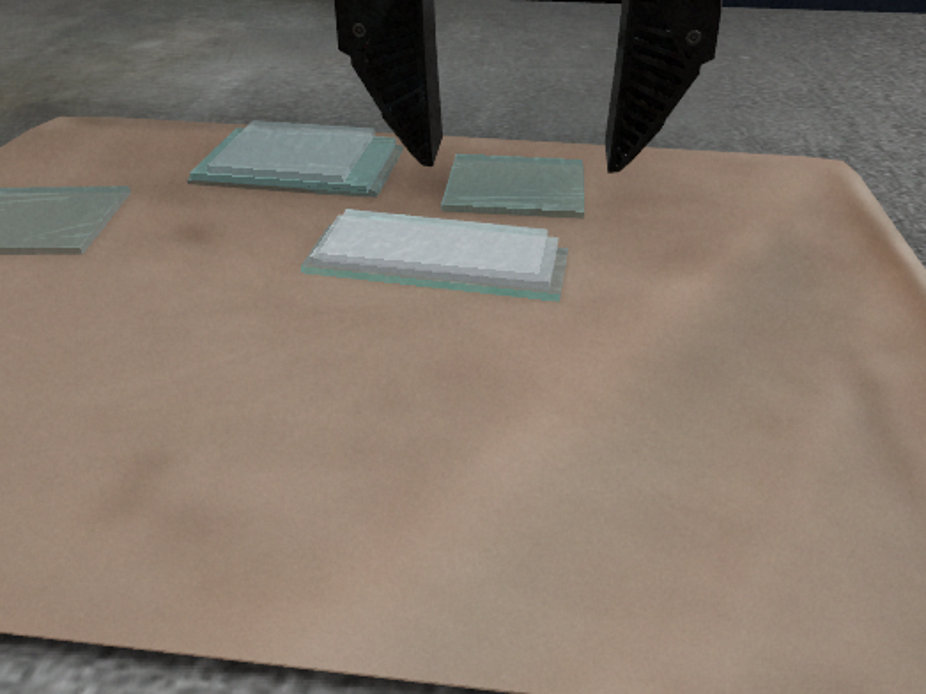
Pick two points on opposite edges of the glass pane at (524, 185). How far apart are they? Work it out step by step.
True size ~ 5.3 cm
Edge pixels: (448, 182), (583, 189)
Apparent size = sqrt((583 - 448)**2 + (189 - 182)**2) = 135 px
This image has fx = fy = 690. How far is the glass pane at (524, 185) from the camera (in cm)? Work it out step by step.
Depth = focal length * true size / apparent size = 690 * 5.3 / 135 = 27.1 cm
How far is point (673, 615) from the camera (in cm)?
13.8
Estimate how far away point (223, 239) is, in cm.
24.3
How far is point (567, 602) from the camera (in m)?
0.14
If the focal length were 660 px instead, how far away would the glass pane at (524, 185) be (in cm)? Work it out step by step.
Depth = focal length * true size / apparent size = 660 * 5.3 / 135 = 25.9 cm
